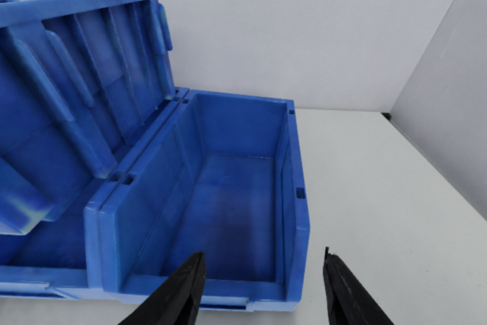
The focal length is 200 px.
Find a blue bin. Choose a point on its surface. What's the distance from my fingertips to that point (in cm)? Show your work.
Where the fingertips would meet: at (264, 268), depth ~ 9.4 cm
Blue bin: at (260, 235), depth ~ 25.2 cm
Forward = object depth - fingertip depth = 25.2 - 9.4 = 15.8 cm
Right of the fingertips ~ -0.9 cm
Down from the fingertips ~ 4.8 cm
Distance = sqrt(forward**2 + right**2 + down**2) = sqrt(15.8**2 + (-0.9)**2 + 4.8**2) = 16.5 cm
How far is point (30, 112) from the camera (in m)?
0.11
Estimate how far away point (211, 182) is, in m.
0.31
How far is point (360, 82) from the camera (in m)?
0.50
